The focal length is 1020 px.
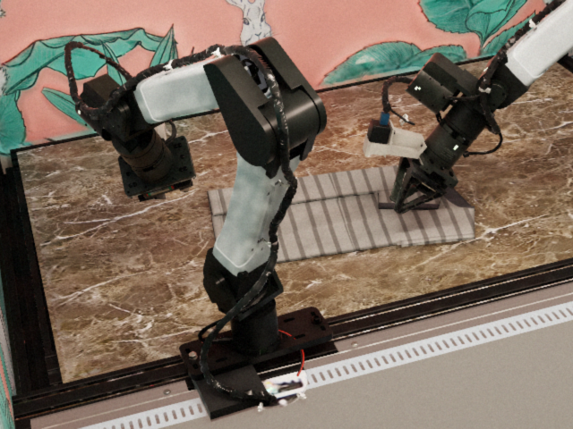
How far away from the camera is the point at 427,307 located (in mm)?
1444

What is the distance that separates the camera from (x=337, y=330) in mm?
1415

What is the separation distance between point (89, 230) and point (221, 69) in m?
0.666

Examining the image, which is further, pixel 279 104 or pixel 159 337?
pixel 159 337

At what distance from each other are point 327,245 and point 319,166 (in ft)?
0.849

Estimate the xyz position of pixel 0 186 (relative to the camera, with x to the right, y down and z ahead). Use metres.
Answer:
(-0.531, -0.052, 1.897)

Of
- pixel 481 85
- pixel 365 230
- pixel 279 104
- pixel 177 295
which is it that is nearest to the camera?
pixel 279 104

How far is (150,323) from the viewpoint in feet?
4.780

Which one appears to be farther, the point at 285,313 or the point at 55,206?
the point at 55,206

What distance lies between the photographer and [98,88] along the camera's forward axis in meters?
1.354

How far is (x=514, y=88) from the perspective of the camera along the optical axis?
55.91 inches

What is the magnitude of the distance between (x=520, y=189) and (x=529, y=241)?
155mm

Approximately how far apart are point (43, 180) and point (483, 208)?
77.8 cm

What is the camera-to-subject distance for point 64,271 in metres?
1.584

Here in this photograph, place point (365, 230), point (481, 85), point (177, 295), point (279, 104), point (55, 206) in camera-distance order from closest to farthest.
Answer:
point (279, 104), point (481, 85), point (177, 295), point (365, 230), point (55, 206)

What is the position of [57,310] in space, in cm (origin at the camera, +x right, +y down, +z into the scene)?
(-33.6, 14.1, 149.9)

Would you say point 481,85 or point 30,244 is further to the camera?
point 30,244

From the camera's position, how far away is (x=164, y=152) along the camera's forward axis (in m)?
1.386

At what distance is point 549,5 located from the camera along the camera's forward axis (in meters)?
1.376

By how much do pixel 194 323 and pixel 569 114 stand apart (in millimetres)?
876

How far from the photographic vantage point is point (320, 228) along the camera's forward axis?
163.0 centimetres

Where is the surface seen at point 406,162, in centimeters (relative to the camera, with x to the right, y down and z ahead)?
(18.2, -8.0, 155.4)

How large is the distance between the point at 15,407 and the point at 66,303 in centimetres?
22.3
